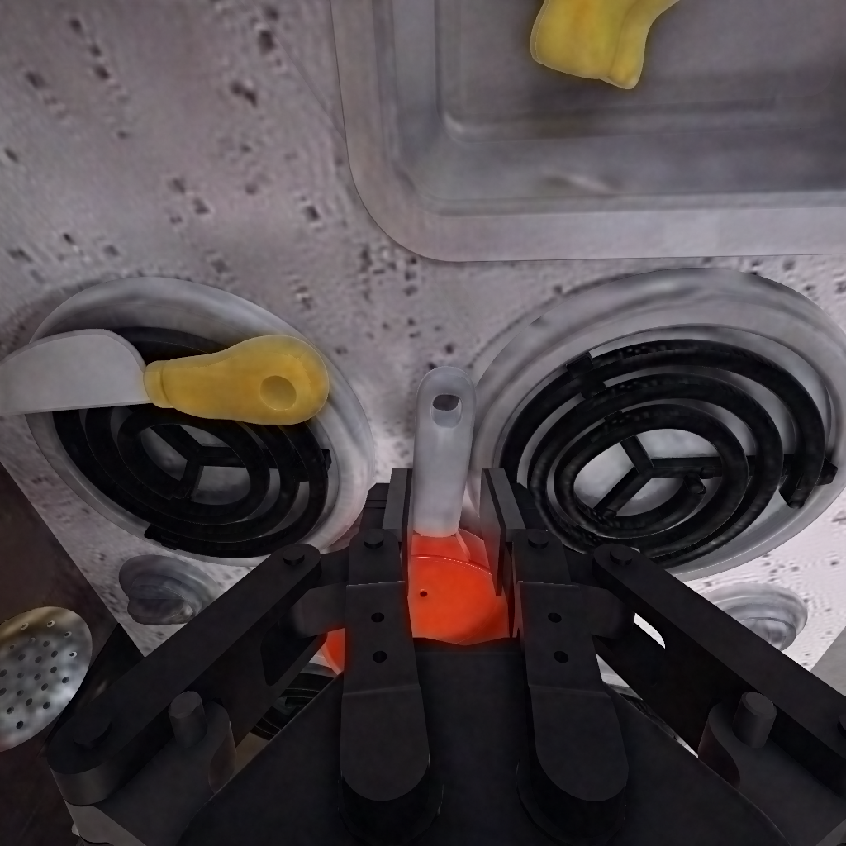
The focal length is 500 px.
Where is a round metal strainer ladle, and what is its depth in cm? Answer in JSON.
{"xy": [28, 717], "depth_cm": 17.2}
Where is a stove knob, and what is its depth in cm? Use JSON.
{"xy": [171, 604], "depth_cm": 25.1}
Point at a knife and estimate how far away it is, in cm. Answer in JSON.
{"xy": [55, 370], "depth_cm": 15.8}
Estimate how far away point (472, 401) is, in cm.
15.2
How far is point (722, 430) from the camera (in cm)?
15.3
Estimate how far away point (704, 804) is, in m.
0.07
